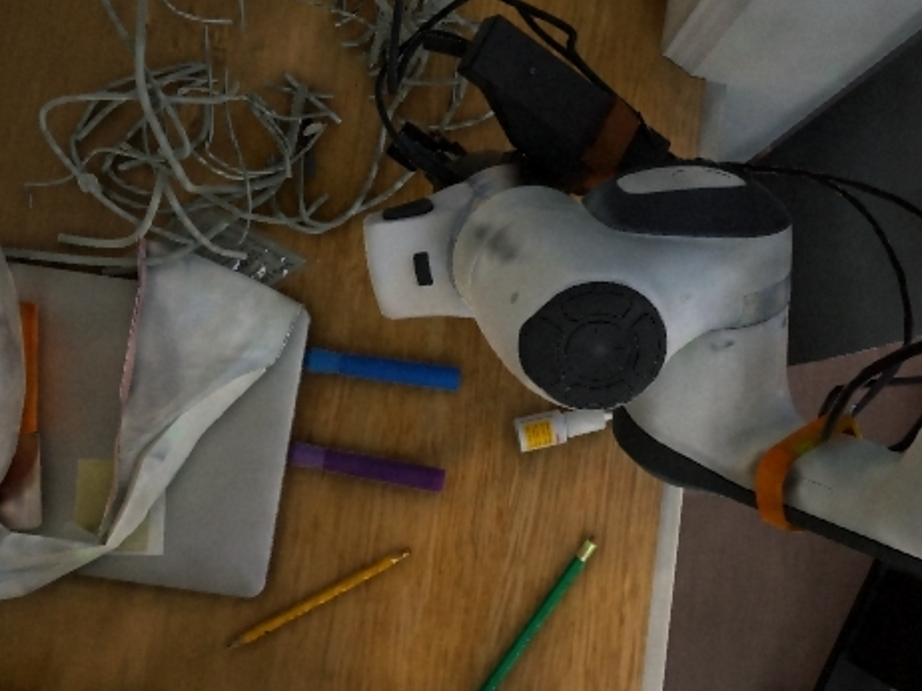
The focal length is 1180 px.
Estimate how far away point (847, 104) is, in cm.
110.2
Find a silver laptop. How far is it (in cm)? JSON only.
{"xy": [188, 536], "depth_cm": 86.9}
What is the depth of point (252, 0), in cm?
95.5
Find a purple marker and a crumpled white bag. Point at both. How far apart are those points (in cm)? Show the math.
Purple marker: pixel (422, 478), depth ~ 88.3 cm
Crumpled white bag: pixel (218, 354), depth ~ 87.2 cm
Gap across the image ~ 17.7 cm
Depth gap = 88.3 - 87.2 = 1.1 cm
Distance = sqrt(gap across the image**2 + depth gap**2) = sqrt(17.7**2 + 1.1**2) = 17.7 cm
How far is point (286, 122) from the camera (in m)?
0.94
